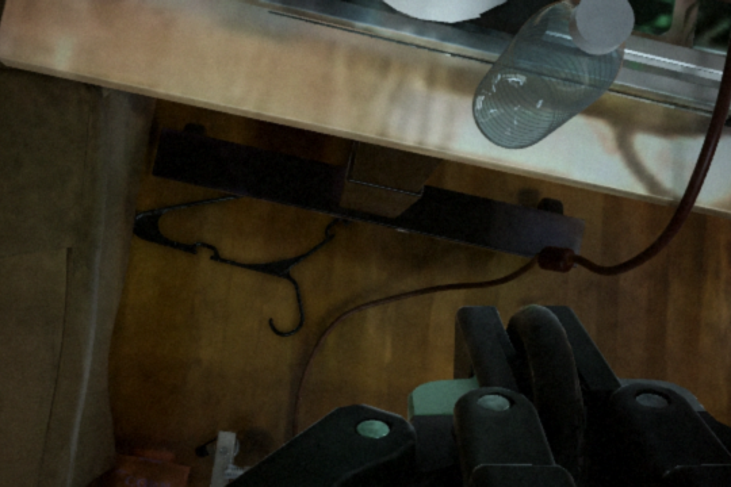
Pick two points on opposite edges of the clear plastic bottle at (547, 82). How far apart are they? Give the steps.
Physical size ≈ 5.8 cm
Edge pixels: (507, 46), (580, 112)
Apparent size = sqrt((580 - 507)^2 + (112 - 46)^2) = 98 px
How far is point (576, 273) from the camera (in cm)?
136.1
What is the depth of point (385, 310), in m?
1.344
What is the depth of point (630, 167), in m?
0.629
